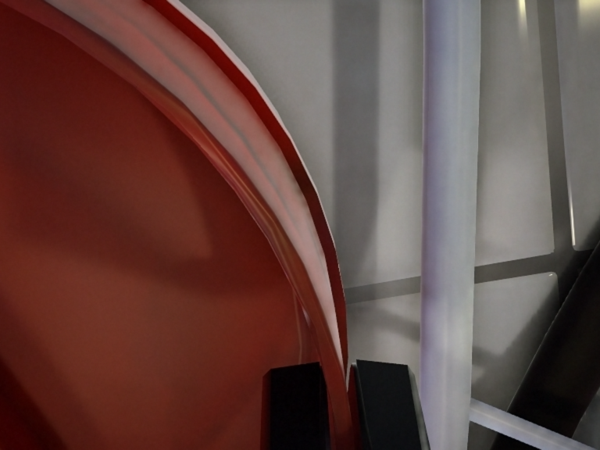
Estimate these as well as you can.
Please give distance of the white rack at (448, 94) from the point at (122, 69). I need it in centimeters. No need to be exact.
6

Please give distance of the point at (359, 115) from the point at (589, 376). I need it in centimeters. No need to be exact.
6

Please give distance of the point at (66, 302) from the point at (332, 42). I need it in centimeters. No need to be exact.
6

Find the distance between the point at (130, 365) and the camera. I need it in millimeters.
129

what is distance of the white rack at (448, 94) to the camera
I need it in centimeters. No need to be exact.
12

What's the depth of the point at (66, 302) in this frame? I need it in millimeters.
126

